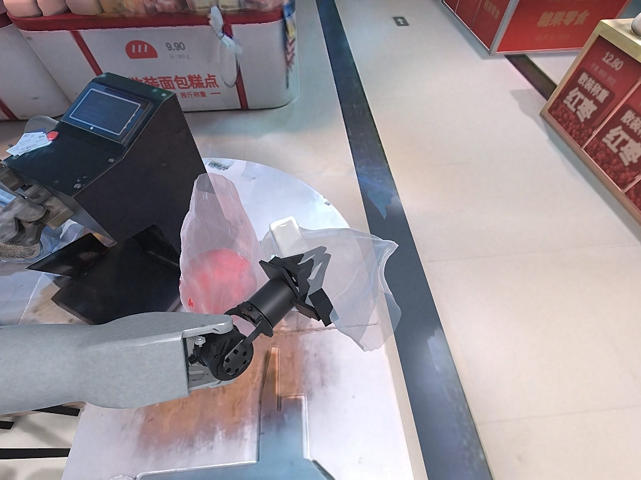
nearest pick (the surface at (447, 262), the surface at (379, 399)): The surface at (379, 399).
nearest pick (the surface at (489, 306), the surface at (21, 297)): The surface at (21, 297).
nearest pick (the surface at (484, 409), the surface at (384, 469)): The surface at (384, 469).
